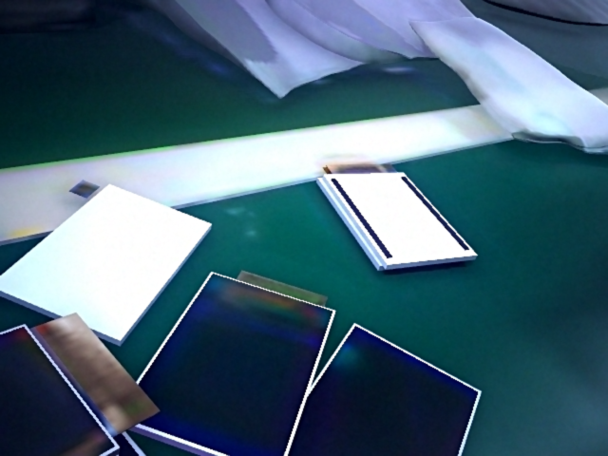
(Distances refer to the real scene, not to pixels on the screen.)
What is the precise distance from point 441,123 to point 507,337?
0.589 feet

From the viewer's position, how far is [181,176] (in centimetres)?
23.6

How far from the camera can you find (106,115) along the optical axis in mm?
277

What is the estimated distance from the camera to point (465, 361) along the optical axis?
0.187m

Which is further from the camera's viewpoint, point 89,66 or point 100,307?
point 89,66

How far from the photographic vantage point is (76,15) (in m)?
0.350

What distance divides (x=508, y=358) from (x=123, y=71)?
258 mm

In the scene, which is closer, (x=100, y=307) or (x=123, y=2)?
(x=100, y=307)

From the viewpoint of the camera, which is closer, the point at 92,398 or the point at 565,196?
the point at 92,398

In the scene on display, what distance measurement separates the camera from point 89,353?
145 mm

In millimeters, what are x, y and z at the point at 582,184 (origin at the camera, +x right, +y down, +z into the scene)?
(163, -25, 322)

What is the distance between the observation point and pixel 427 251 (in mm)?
224

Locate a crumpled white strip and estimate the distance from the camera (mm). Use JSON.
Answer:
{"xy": [545, 97], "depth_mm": 383}

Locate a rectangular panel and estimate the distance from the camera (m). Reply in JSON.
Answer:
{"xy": [347, 218], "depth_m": 0.235}

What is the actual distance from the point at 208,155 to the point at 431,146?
13.2 cm

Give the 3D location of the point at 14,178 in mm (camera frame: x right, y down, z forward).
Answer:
(-110, -19, 211)

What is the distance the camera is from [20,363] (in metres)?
0.135

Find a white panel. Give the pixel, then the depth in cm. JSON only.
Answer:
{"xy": [123, 253], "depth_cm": 18.7}

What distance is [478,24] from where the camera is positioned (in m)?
0.451

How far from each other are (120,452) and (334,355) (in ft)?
0.228
